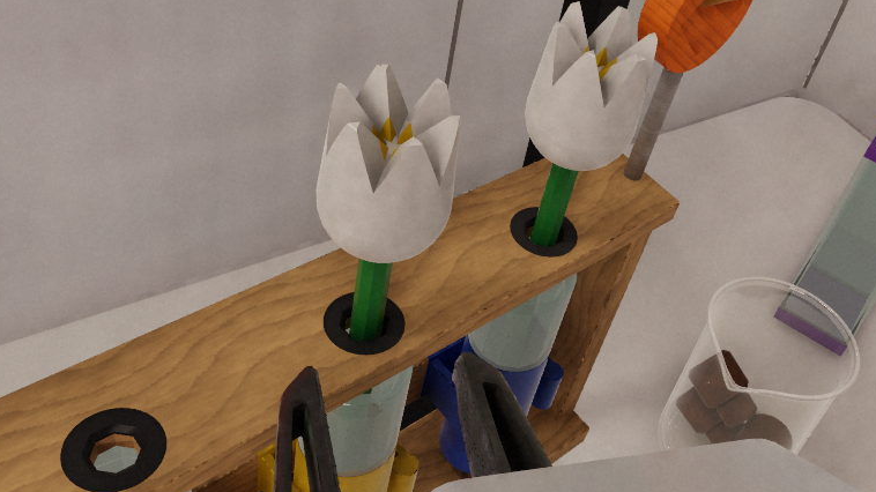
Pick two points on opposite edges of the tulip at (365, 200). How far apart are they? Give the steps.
True size ≈ 2.8 cm
Endpoints: (316, 191), (449, 216)
Size in pixels = sqrt((449 - 316)^2 + (216 - 191)^2) = 135 px
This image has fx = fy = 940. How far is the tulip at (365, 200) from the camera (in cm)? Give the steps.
Depth = focal length * true size / size in pixels = 940 * 2.8 / 135 = 19.5 cm
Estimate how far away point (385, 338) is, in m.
0.230
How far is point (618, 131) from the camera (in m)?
0.229
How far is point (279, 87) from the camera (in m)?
0.497
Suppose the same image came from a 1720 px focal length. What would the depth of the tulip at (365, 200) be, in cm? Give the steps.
Depth = focal length * true size / size in pixels = 1720 * 2.8 / 135 = 35.7 cm
